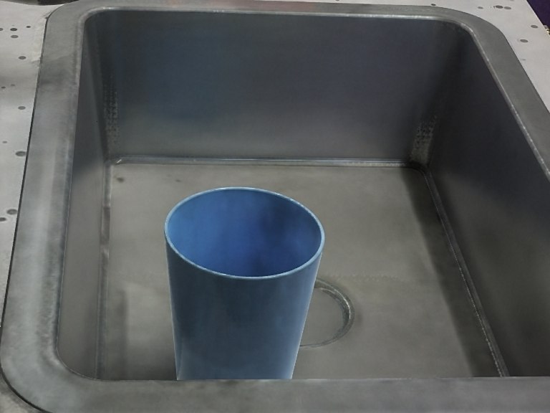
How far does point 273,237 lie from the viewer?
380mm

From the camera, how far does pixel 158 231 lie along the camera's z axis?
0.465m

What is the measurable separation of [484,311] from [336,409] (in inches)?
6.19

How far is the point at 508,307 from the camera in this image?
0.412 meters

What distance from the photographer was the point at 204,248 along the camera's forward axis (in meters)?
0.380

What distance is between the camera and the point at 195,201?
369 millimetres

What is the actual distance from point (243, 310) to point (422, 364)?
9.4cm

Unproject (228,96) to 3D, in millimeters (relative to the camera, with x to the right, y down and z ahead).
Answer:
(-20, -47, 500)

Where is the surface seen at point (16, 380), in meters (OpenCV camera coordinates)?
(-0.064, 0.043, 0.290)

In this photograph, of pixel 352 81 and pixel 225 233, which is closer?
pixel 225 233

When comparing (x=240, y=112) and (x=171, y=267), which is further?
(x=240, y=112)

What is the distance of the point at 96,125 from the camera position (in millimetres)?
478

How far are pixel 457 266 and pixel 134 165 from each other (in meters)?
0.146

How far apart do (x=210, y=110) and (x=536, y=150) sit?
0.154 m

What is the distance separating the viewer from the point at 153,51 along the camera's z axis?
487 mm

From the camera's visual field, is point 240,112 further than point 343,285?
Yes

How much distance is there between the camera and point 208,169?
50.7 cm
